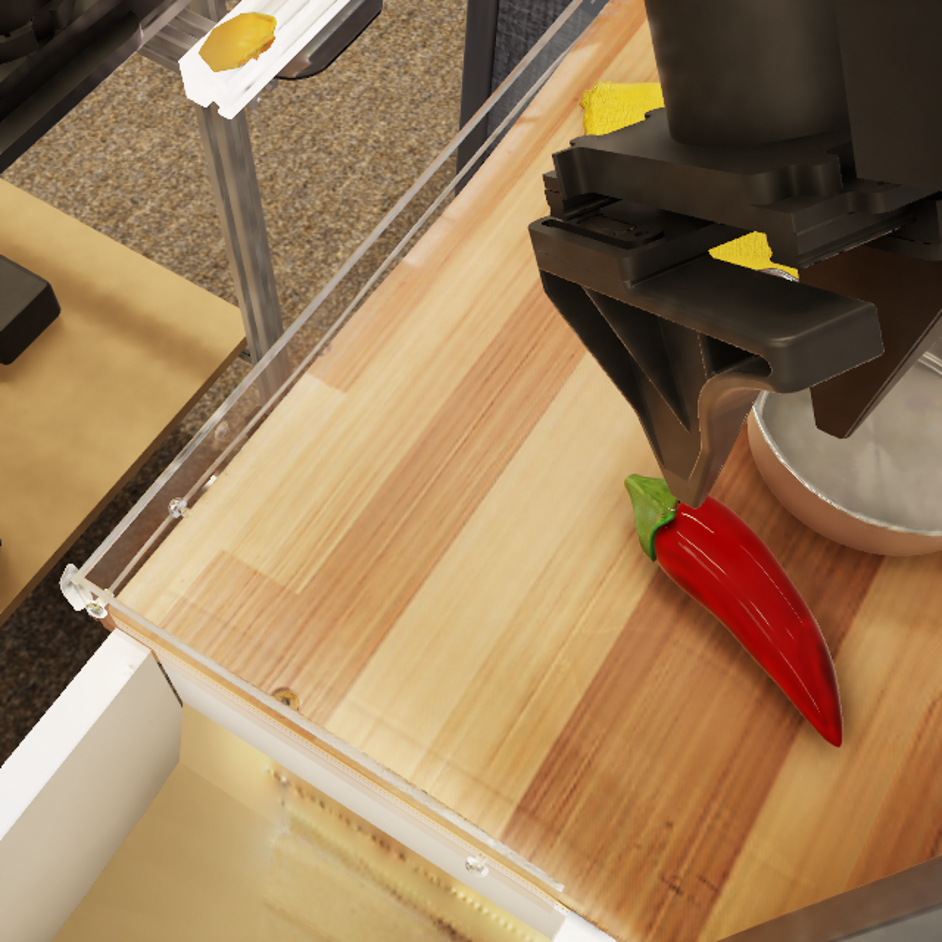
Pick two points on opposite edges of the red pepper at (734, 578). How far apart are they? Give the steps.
True size ≈ 8.7 cm
Edges: (633, 474), (838, 686)
Apparent size = √((838 − 633)² + (686 − 474)²) = 295 px
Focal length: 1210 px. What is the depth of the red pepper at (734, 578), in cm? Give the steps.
Distance from the camera = focal length × true size / apparent size = 1210 × 8.7 / 295 = 35.7 cm
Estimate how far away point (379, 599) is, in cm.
37.3
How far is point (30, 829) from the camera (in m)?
0.362
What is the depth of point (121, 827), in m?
0.429
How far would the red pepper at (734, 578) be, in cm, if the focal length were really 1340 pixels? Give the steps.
Distance from the camera = focal length × true size / apparent size = 1340 × 8.7 / 295 = 39.5 cm
